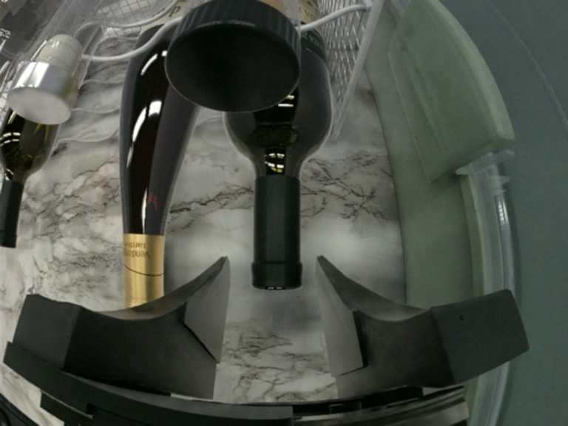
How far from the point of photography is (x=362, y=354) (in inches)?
2.44

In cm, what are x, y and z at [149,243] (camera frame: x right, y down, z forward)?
(-8.6, 2.0, 14.2)

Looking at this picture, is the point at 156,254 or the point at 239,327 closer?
the point at 156,254

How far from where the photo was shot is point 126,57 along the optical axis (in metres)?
0.106

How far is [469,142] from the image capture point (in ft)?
0.235

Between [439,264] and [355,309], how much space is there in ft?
0.272

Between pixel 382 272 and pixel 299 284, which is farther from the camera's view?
pixel 382 272

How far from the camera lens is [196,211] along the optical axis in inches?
7.48

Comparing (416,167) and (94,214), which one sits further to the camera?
(94,214)

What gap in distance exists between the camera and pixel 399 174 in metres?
0.179

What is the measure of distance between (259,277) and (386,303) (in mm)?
73

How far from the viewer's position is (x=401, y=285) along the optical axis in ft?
0.589

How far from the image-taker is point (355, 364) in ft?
0.220

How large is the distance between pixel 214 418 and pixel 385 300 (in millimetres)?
71

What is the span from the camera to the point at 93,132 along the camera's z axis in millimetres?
207

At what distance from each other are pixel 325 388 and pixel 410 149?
0.191 meters

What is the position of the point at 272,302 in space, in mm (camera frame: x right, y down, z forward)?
(-9, 66, 176)
